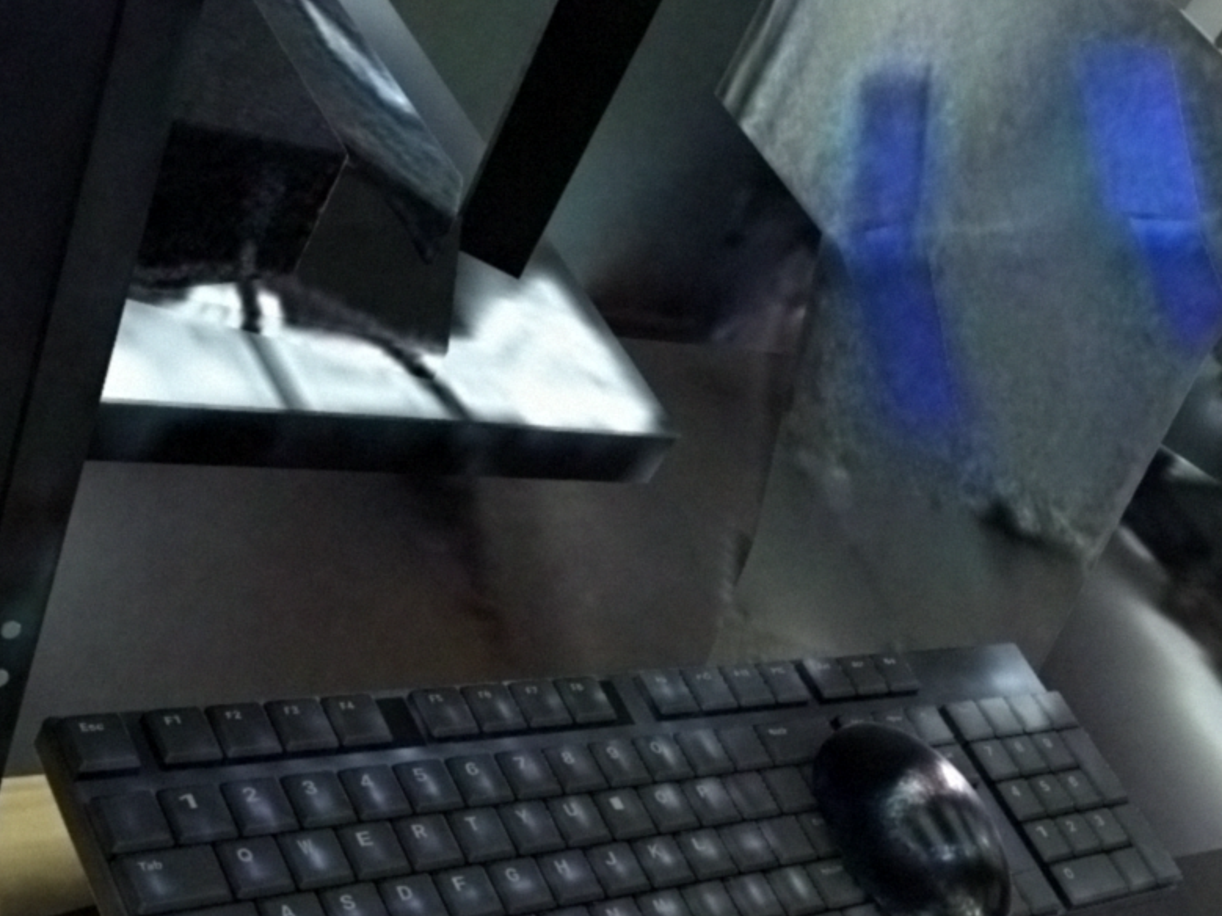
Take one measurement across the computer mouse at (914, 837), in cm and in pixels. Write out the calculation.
True size ≈ 5.1 cm
Edges: (859, 879), (975, 793)
Size in the image = √((975 - 859)² + (879 - 793)²) = 144 px
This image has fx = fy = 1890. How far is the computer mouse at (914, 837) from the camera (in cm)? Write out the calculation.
Distance from the camera = focal length · true size / size in the image = 1890 · 5.1 / 144 = 66.9 cm
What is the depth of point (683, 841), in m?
0.605
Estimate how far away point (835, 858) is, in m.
0.640
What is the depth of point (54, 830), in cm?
57.5
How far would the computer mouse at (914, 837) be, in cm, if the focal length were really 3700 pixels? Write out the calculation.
Distance from the camera = focal length · true size / size in the image = 3700 · 5.1 / 144 = 131.0 cm
